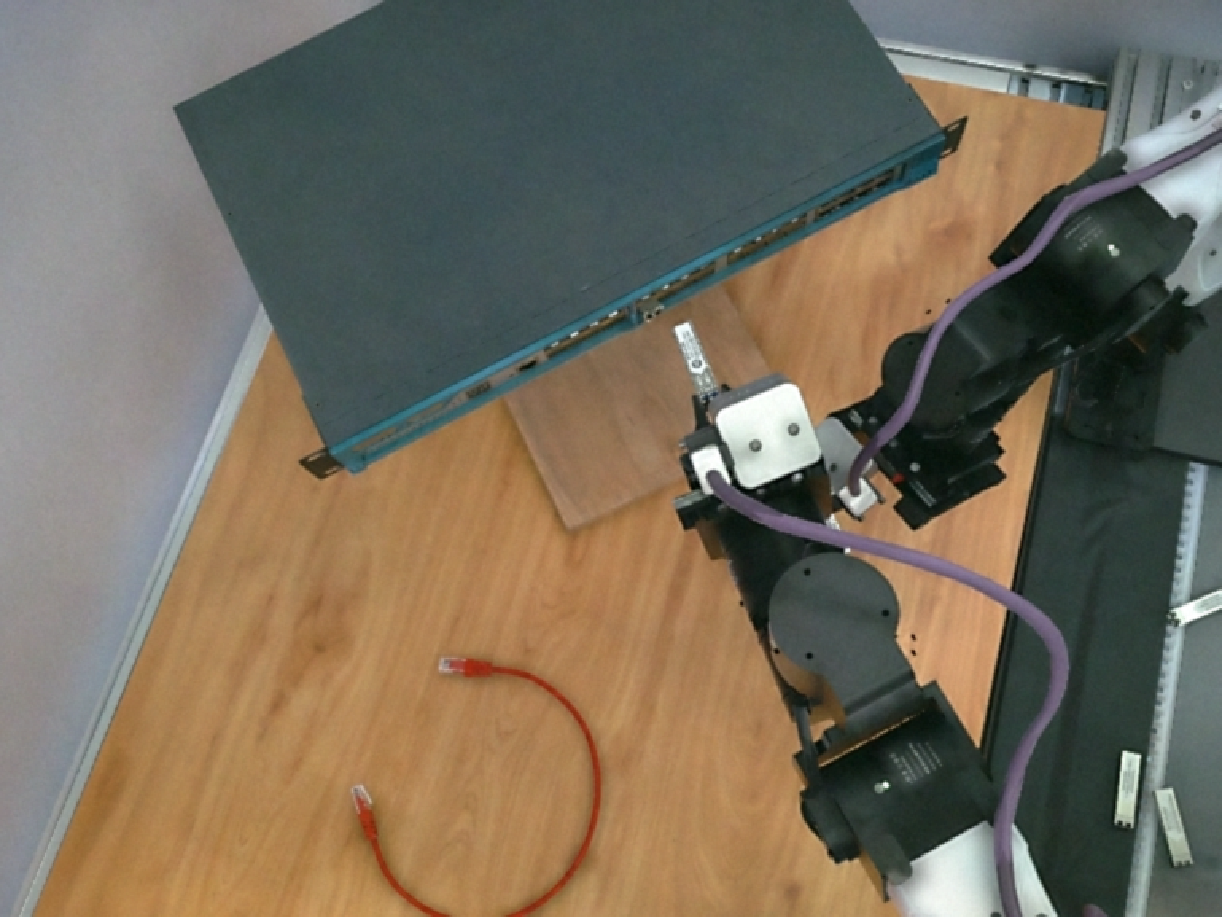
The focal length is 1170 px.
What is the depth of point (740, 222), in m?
0.746
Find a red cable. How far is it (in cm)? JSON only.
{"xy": [597, 787], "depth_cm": 94.2}
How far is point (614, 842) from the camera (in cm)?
93.7
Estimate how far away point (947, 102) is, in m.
1.119
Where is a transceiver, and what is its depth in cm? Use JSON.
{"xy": [1130, 769], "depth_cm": 90.6}
